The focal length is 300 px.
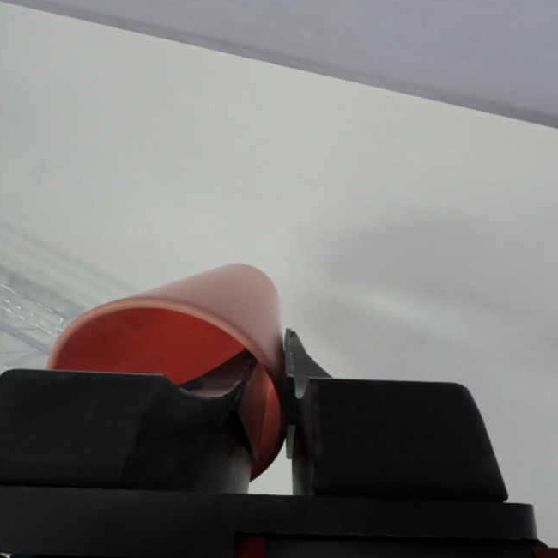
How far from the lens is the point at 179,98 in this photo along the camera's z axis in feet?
1.261

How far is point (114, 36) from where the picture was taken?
40.0 cm

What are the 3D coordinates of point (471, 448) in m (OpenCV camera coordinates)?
(0.021, 0.019, 0.028)

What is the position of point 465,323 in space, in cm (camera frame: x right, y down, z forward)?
(21.1, 5.4, 31.6)

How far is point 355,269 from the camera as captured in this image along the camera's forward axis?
0.341 metres

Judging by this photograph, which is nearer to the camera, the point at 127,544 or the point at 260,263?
the point at 127,544

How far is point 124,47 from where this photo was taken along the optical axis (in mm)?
398

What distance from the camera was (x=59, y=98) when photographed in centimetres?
41.5

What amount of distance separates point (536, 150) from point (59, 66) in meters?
0.538

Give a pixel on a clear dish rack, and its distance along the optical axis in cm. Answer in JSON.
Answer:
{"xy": [15, 331], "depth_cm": 29.1}

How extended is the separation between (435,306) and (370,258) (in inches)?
3.58

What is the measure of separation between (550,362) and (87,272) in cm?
56.4

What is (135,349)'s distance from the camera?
5.96 inches

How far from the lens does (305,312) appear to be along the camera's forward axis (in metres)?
0.352

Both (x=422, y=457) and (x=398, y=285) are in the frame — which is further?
(x=398, y=285)

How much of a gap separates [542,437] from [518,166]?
0.298 metres

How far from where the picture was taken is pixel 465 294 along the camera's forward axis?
0.317 m

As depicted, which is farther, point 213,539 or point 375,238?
point 375,238
